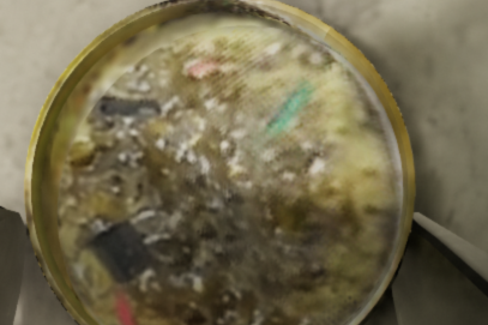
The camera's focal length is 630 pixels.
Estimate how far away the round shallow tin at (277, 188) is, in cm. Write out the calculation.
True size ≈ 8.2 cm
Opposite edges: (23, 188), (416, 188)
Size in pixels = 416 − 23 = 393 px
Distance from the camera = focal length × true size ÷ size in pixels = 630 × 8.2 ÷ 393 = 13.1 cm
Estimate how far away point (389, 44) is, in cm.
15.3
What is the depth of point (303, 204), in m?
0.13
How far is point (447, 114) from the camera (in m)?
0.15
